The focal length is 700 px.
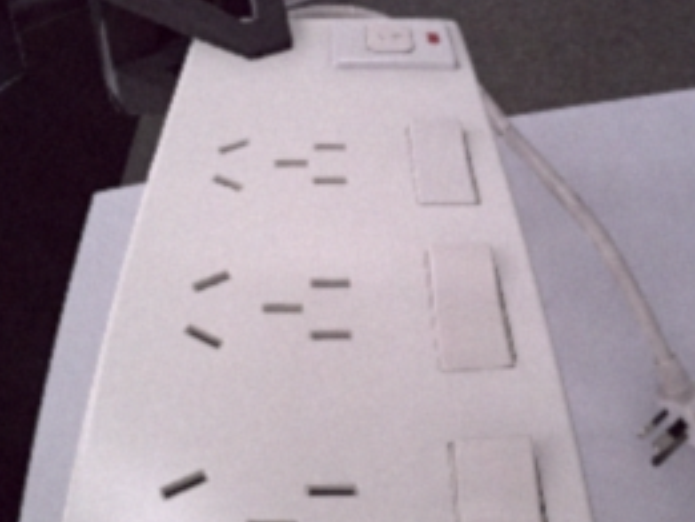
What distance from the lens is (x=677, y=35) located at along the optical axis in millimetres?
1030

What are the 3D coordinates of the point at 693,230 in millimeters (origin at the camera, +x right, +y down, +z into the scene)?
(189, -15, 349)

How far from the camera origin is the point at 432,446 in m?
0.112

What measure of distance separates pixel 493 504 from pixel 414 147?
91 millimetres

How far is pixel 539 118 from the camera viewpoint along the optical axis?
1.412 feet

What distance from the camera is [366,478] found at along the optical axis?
108 mm

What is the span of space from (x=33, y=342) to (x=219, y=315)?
1.584 metres

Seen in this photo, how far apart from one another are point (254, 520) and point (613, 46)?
1174 millimetres

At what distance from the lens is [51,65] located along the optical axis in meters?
1.620

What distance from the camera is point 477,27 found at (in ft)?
4.217

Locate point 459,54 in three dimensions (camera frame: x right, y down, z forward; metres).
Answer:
(0.034, -0.062, 0.201)

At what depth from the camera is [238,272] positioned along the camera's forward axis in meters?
0.138

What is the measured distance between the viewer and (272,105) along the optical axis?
180mm

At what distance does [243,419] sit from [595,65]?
3.756 ft

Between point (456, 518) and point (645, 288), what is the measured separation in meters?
0.292

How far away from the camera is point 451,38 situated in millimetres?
207

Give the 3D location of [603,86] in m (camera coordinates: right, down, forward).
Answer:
(0.429, -0.288, 1.086)
